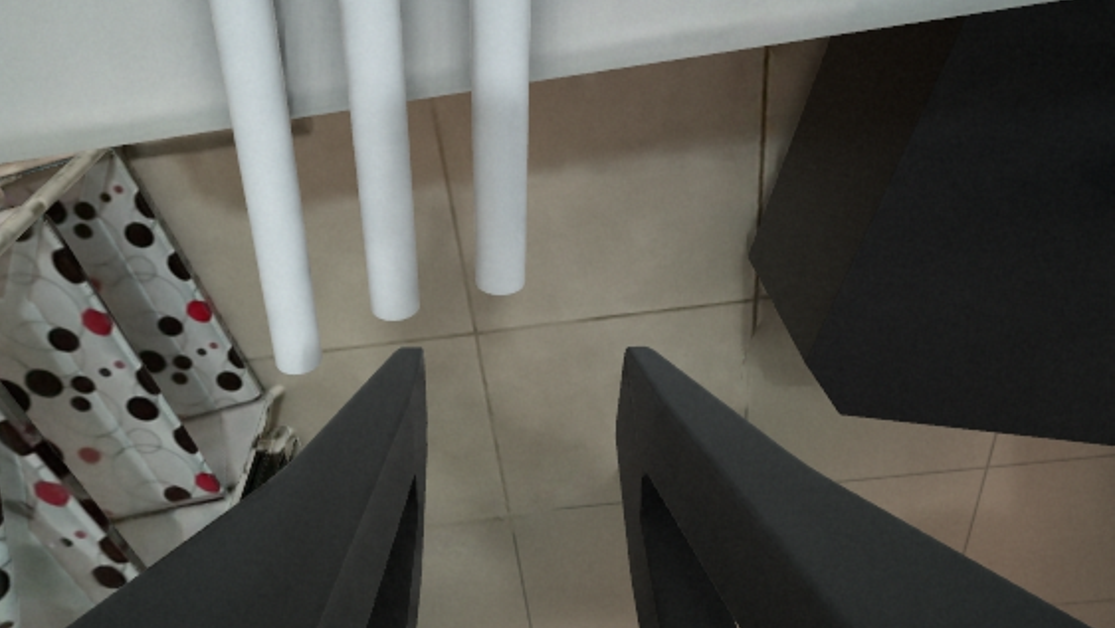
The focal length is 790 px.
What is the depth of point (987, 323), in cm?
77.5
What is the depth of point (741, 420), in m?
0.068
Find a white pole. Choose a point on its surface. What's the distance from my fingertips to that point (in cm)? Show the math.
Where the fingertips would meet: at (522, 389), depth ≈ 9.5 cm
White pole: at (292, 315), depth ≈ 17.0 cm
Forward = object depth − fingertip depth = 17.0 − 9.5 = 7.5 cm
Right of the fingertips ≈ -4.6 cm
Down from the fingertips ≈ -0.4 cm
Straight-line distance = √(forward² + right² + down²) = √(7.5² + (-4.6)² + (-0.4)²) = 8.8 cm
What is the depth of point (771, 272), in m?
0.907
